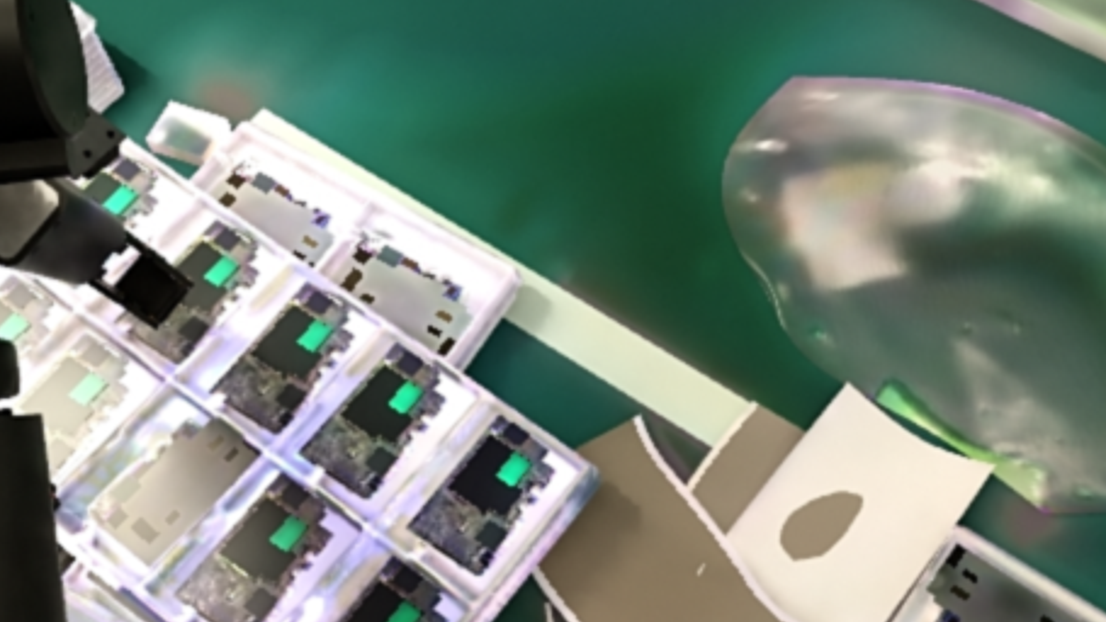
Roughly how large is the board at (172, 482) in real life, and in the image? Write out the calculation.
Physical size ≈ 9.0 cm
Edge pixels: (116, 539), (228, 427)
Size in pixels = √((228 - 116)² + (539 - 427)²) = 158 px
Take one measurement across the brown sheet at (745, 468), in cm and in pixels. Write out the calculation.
Physical size ≈ 4.1 cm
Edge pixels: (715, 444), (765, 484)
Size in pixels = √((765 - 715)² + (484 - 444)²) = 64 px
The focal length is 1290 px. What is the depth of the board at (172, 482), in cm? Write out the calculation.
Distance = focal length × physical size / size in pixels = 1290 × 9.0 / 158 = 73.5 cm
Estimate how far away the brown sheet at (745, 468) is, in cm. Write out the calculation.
Distance = focal length × physical size / size in pixels = 1290 × 4.1 / 64 = 82.6 cm
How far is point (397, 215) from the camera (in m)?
0.852
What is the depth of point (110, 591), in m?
0.740
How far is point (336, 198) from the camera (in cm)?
85.9
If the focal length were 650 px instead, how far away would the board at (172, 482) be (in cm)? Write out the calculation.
Distance = focal length × physical size / size in pixels = 650 × 9.0 / 158 = 37.0 cm
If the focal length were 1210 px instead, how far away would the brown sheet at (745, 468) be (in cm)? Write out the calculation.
Distance = focal length × physical size / size in pixels = 1210 × 4.1 / 64 = 77.5 cm
